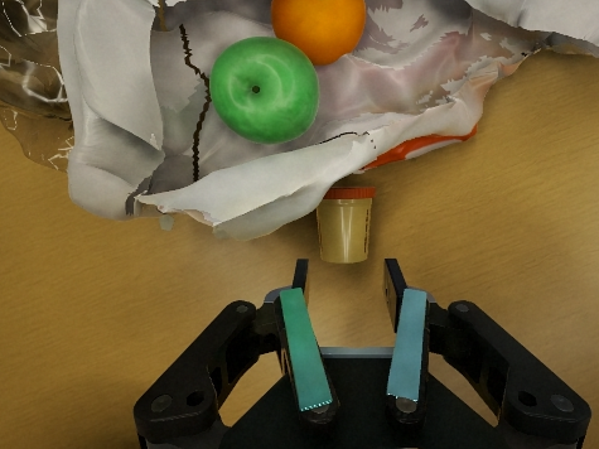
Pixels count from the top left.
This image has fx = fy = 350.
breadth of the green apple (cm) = 8
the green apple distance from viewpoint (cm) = 23
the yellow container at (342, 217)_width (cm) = 4
